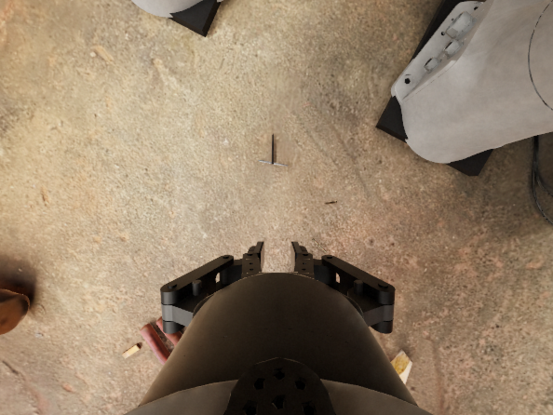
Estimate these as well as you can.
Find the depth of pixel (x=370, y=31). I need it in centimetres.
~29.1 centimeters
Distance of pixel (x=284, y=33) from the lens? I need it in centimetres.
~29.2 centimeters
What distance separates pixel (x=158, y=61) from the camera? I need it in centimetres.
~29.5 centimeters
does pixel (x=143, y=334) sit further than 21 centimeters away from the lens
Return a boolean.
True
